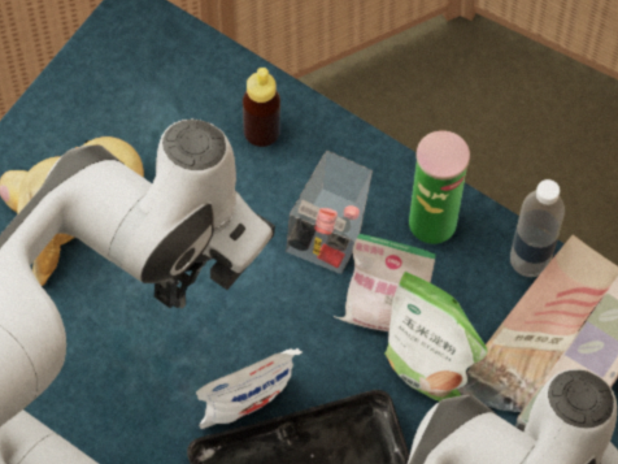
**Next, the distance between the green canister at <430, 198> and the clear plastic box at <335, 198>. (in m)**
Approx. 0.14 m.

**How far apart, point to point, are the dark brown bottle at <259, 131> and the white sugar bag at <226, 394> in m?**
Approx. 0.44 m.

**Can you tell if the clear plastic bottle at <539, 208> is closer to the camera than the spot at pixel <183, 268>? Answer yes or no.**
No.

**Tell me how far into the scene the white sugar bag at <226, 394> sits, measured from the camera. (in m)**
Approx. 2.52 m.

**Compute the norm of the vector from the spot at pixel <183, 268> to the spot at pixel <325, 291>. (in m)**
Approx. 0.62 m.

